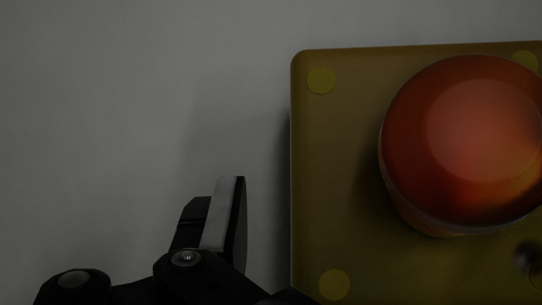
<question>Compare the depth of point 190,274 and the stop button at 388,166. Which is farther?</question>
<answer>stop button at 388,166</answer>
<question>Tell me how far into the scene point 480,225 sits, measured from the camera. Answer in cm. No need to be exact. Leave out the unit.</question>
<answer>13</answer>
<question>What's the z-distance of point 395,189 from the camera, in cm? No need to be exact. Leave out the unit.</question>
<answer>14</answer>
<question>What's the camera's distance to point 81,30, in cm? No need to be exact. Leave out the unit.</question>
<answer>23</answer>
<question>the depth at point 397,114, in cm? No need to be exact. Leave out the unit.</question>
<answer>14</answer>
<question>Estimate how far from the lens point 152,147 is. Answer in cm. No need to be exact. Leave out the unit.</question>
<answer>22</answer>
